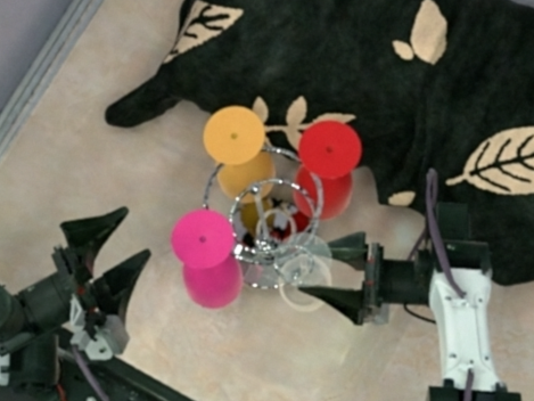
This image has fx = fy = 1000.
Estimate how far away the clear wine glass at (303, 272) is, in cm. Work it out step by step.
Physical span ≈ 6.2 cm
Edge pixels: (278, 272), (330, 272)
Span in the image = 330 - 278 = 52 px
Depth = focal length · physical span / span in the image = 1000 · 6.2 / 52 = 119.2 cm
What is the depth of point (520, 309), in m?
1.436
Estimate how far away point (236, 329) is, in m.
1.472
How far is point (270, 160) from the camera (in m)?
1.392
